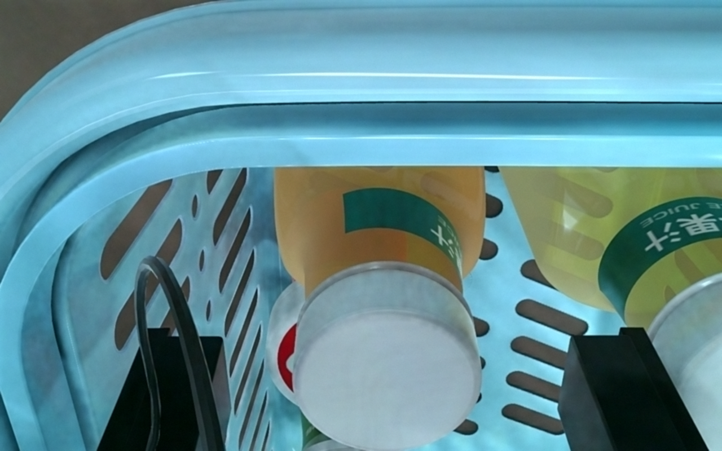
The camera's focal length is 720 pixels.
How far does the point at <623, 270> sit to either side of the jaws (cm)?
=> 5.7 right
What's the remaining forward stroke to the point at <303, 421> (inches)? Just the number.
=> 4.5
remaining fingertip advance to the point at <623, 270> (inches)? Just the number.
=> 0.9
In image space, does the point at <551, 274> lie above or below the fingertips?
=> above
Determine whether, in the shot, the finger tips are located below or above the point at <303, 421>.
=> above
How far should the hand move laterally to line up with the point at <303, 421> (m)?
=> 0.033 left
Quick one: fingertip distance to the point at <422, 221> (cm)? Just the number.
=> 2.8
